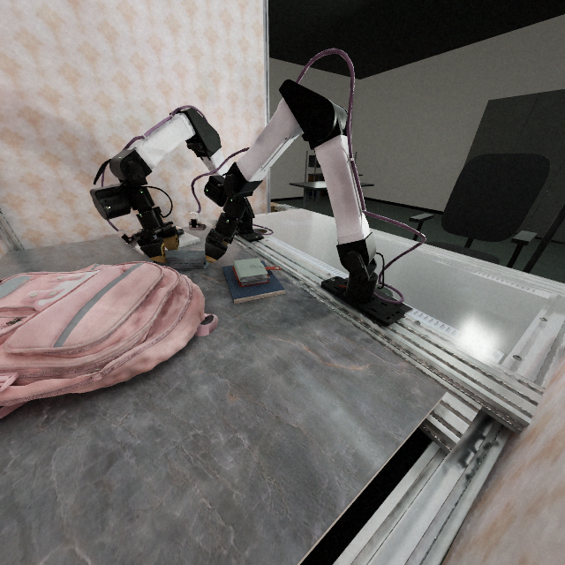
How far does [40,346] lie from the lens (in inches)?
11.51

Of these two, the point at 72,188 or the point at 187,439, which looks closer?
the point at 187,439

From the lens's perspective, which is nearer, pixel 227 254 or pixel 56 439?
pixel 56 439

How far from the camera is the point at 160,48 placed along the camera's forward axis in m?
0.811

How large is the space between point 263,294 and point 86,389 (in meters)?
0.339

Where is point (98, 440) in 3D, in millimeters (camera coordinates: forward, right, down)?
(266, -223, 191)

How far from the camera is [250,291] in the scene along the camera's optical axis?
0.534 metres

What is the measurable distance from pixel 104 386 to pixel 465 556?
1.470 ft

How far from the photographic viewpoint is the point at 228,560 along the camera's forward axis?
7.44 inches

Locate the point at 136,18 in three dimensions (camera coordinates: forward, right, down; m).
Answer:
(0.751, -0.498, -0.899)

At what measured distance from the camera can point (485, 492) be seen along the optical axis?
0.271 m

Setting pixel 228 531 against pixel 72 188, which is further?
pixel 72 188

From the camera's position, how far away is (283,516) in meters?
0.212

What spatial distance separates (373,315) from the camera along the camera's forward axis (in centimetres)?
46.6

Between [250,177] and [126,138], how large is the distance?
0.700 meters

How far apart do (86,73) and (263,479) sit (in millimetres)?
1222

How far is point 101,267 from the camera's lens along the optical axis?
1.797 ft
